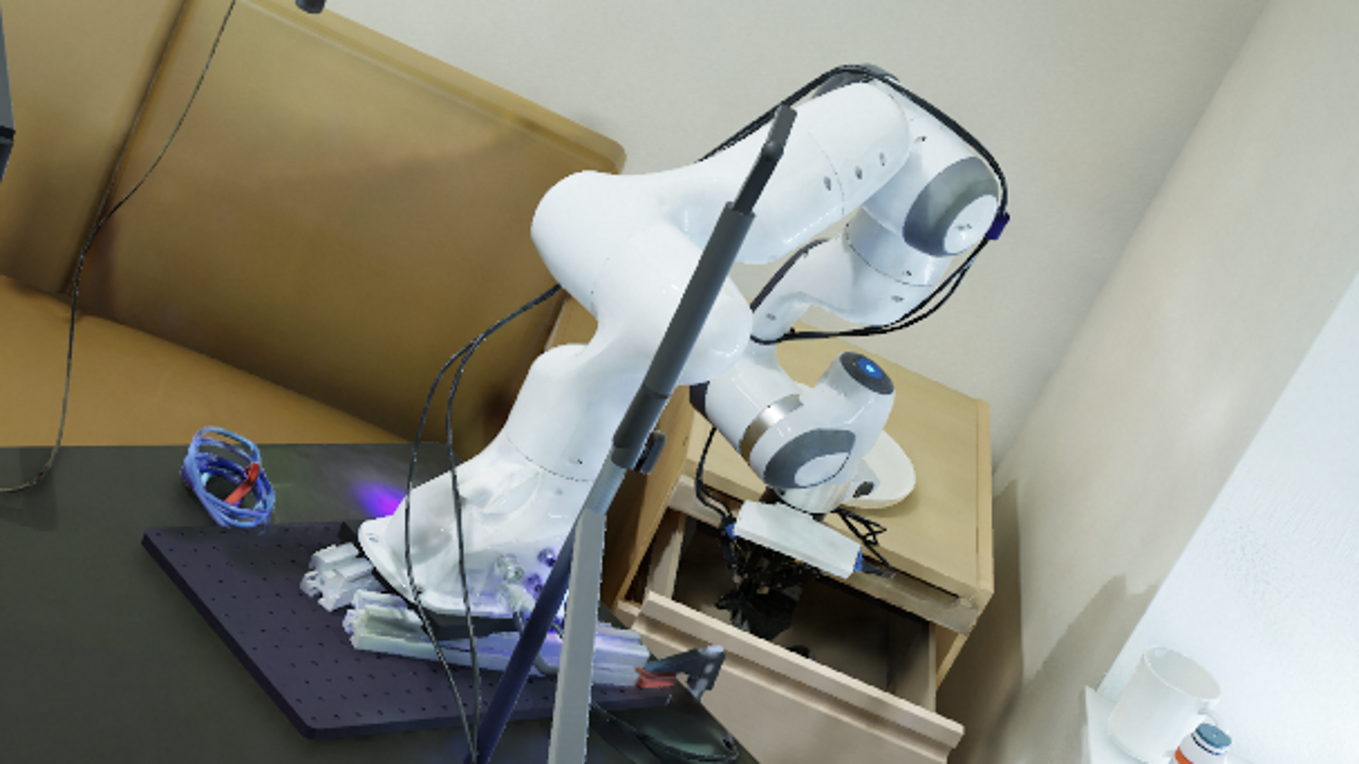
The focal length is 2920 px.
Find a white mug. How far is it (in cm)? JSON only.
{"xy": [1147, 735], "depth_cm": 306.3}
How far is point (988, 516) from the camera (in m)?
3.563
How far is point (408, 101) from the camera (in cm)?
368.0
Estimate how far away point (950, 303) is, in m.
4.010
